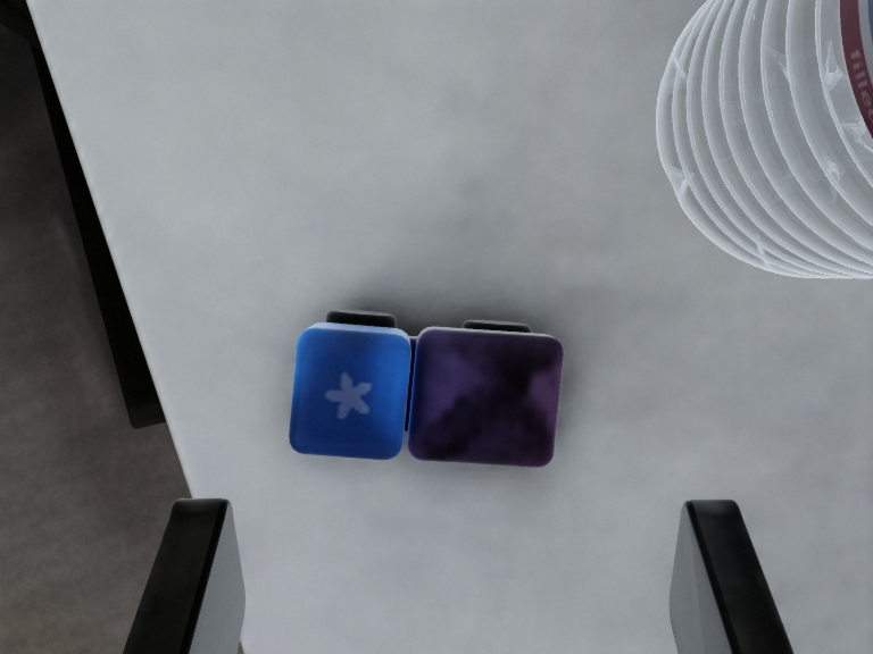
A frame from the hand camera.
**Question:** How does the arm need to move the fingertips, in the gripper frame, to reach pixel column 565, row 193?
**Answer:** Right 2.4 cm; up 1.3 cm; forward 8.5 cm.

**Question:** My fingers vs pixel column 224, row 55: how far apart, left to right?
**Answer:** Left 4.5 cm.

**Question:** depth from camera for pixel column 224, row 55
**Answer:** About 20.4 cm.

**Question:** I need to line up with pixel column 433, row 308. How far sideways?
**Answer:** Left 0.3 cm.

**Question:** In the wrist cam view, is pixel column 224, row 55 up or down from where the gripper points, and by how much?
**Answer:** Up 3.9 cm.

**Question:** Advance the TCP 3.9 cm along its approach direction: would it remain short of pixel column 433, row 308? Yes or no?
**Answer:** Yes.

